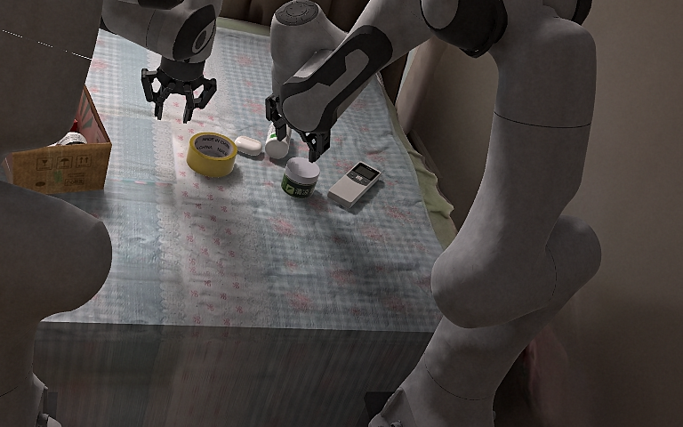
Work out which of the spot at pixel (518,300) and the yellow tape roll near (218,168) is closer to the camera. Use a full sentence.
Depth-wise, of the spot at pixel (518,300) and the yellow tape roll near (218,168), the nearer is the spot at pixel (518,300).
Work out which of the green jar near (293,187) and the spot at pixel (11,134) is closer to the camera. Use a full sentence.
Depth-wise, of the green jar near (293,187) and the spot at pixel (11,134), the nearer is the spot at pixel (11,134).
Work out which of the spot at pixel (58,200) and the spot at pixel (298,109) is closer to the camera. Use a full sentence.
Depth-wise, of the spot at pixel (58,200) and the spot at pixel (298,109), the nearer is the spot at pixel (58,200).
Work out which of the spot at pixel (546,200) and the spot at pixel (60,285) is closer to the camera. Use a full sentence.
Depth-wise, of the spot at pixel (546,200) and the spot at pixel (60,285), the nearer is the spot at pixel (60,285).
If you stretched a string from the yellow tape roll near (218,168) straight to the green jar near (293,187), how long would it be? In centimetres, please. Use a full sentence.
Measured point to point, the yellow tape roll near (218,168) and the green jar near (293,187) are 14.9 centimetres apart.
